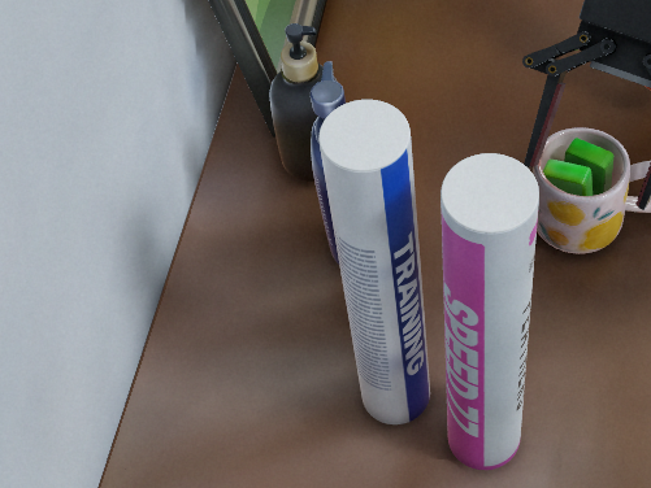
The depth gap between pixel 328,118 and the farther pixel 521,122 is 48cm.
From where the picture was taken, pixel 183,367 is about 126cm away.
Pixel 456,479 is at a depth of 117cm.
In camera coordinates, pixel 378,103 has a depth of 91cm.
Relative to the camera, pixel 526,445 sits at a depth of 118cm.
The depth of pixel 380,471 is 118cm.
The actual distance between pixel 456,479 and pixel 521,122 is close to 43cm.
